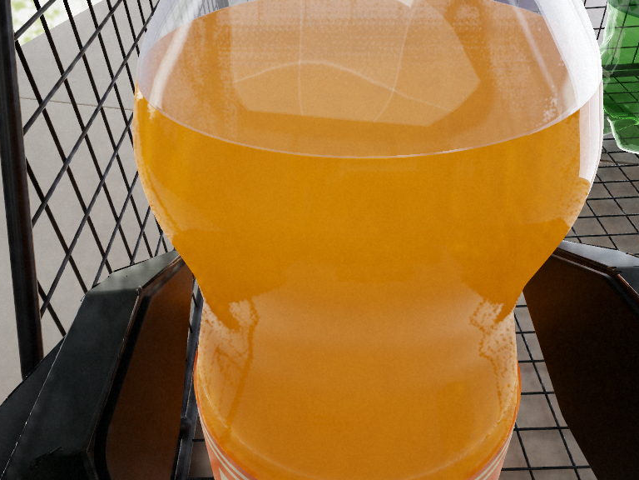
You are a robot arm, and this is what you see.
Query: distance from camera to the black wire rack located at (5, 117)?
Result: 9.2cm.
Query: distance from camera to the point at (487, 474)?
Result: 9.9cm.
Query: distance from camera to the point at (9, 103)?
Result: 9.2cm.
